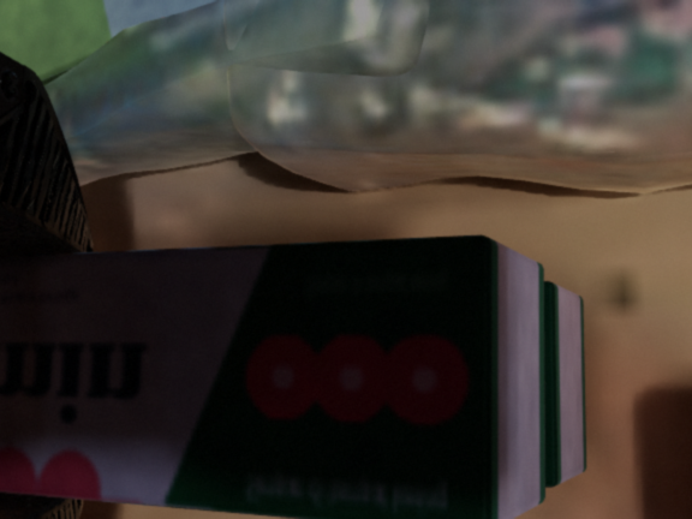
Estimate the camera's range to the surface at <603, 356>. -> 224 millimeters
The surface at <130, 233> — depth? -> 287 millimeters
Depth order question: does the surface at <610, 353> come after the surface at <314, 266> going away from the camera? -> yes
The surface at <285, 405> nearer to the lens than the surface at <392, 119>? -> yes
